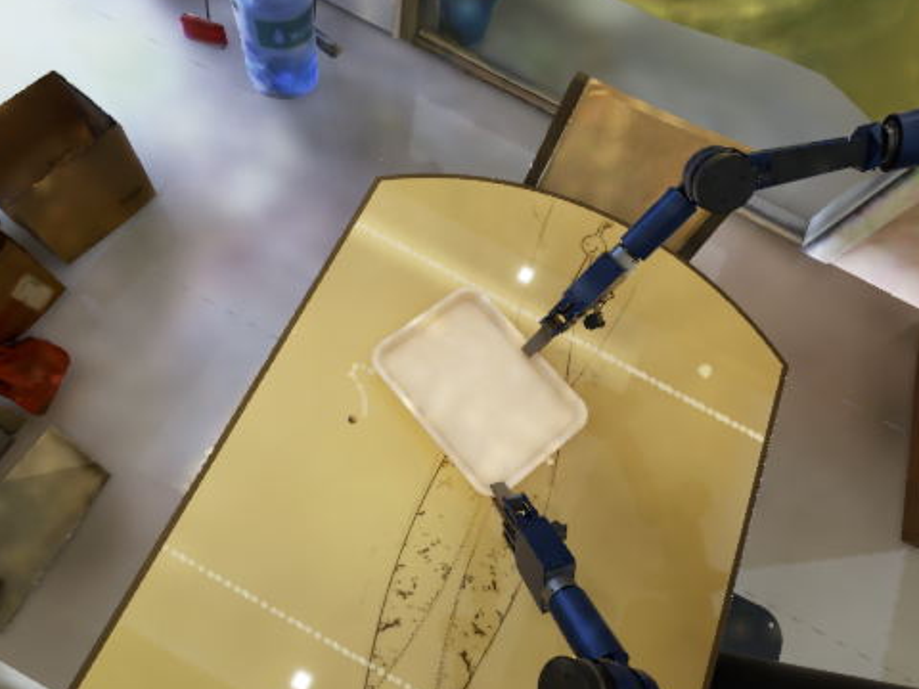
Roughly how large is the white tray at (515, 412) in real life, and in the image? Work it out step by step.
Physical span ~ 30.3 cm
Endpoints: (420, 316), (543, 461)
Apparent span = sqrt((543 - 420)**2 + (461 - 316)**2) = 190 px
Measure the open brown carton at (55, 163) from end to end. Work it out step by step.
Physical span ~ 42.0 cm
Endpoints: (4, 212), (108, 113)
Apparent span = sqrt((108 - 4)**2 + (212 - 113)**2) = 144 px
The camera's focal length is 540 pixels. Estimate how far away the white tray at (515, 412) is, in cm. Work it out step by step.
Depth = focal length * physical span / apparent span = 540 * 30.3 / 190 = 86.1 cm
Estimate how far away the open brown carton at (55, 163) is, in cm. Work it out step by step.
Depth = focal length * physical span / apparent span = 540 * 42.0 / 144 = 157.5 cm
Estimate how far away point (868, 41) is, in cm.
144.1
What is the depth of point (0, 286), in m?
1.48
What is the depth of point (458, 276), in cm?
97.0
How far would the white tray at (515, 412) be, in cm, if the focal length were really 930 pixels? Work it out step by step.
Depth = focal length * physical span / apparent span = 930 * 30.3 / 190 = 148.3 cm
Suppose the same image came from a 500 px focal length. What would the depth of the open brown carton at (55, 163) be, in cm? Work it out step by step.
Depth = focal length * physical span / apparent span = 500 * 42.0 / 144 = 145.8 cm
